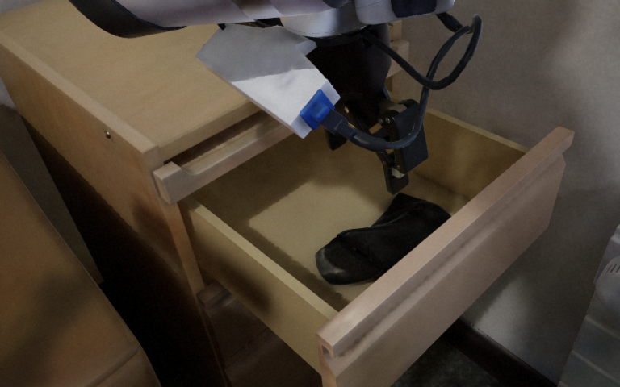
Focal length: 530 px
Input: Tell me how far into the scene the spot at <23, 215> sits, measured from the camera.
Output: 518 millimetres
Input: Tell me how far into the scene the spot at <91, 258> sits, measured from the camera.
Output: 1204 millimetres
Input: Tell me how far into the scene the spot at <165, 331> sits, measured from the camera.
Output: 953 millimetres
